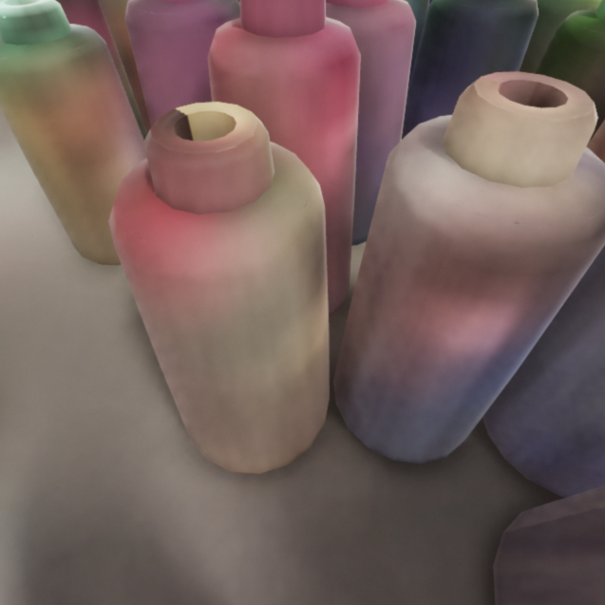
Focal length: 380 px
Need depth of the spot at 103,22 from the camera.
approximately 19.8 cm
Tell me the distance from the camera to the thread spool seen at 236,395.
approximately 10.3 cm
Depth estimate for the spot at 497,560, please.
approximately 13.2 cm
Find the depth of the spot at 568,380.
approximately 11.3 cm
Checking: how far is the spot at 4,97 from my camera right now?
approximately 14.3 cm
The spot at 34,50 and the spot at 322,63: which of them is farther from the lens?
the spot at 34,50
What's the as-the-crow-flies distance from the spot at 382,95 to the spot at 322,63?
approximately 7.0 cm
